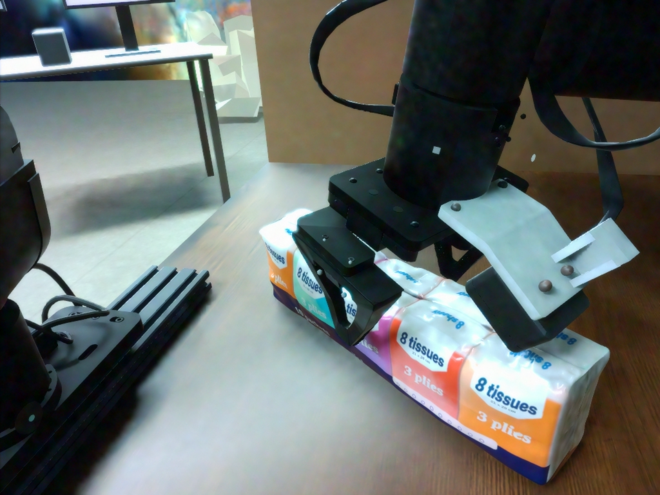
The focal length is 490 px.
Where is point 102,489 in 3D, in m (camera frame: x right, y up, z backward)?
(-0.131, -0.139, -0.281)

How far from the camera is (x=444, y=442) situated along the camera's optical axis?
0.296 meters

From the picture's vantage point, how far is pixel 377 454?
11.48 inches

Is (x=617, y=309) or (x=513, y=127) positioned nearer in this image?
(x=617, y=309)

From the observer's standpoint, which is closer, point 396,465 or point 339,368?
point 396,465

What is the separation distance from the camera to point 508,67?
0.204 metres

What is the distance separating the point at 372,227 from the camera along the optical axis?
24.3 cm

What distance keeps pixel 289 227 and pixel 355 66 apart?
365 millimetres

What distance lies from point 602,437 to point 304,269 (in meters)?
0.219

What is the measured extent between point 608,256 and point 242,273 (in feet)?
1.111

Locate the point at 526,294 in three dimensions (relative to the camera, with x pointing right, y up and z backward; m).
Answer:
(0.086, -0.021, -0.212)

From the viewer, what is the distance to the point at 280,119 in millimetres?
741

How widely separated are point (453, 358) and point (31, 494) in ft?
0.811

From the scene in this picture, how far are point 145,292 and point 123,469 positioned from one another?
0.166 metres

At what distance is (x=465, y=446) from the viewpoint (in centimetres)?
29.3

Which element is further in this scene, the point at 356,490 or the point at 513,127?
the point at 513,127

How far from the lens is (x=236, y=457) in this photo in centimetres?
29.5

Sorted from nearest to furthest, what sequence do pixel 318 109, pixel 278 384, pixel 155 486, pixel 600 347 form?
pixel 600 347 < pixel 155 486 < pixel 278 384 < pixel 318 109

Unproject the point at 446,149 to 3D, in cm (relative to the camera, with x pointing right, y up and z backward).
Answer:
(5.4, 4.5, -22.6)

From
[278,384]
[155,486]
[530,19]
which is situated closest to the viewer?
[530,19]

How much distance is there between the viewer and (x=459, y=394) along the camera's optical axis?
276mm

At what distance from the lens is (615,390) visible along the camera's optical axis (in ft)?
1.066

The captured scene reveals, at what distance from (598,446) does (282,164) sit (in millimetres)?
589
